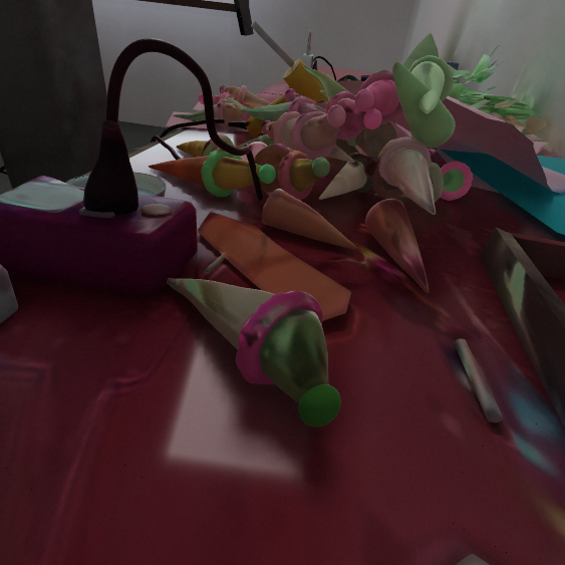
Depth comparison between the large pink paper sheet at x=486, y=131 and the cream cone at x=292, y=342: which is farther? large pink paper sheet
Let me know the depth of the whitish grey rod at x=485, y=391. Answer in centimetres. 14
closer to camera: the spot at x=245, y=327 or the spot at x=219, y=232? spot at x=245, y=327
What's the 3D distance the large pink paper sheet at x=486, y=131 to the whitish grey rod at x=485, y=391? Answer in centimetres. 29
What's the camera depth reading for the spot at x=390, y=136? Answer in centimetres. 33
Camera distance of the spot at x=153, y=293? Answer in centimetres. 19
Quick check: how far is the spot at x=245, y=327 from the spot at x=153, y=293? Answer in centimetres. 8
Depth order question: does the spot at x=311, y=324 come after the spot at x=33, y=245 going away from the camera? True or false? false
